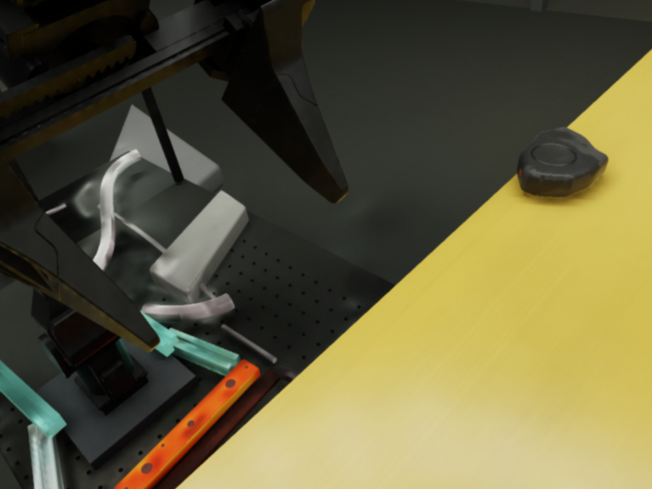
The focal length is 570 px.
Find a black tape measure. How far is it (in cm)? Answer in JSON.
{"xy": [556, 157], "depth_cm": 61.6}
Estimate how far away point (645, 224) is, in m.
0.559
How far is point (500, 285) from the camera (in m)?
0.530
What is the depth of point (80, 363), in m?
0.594
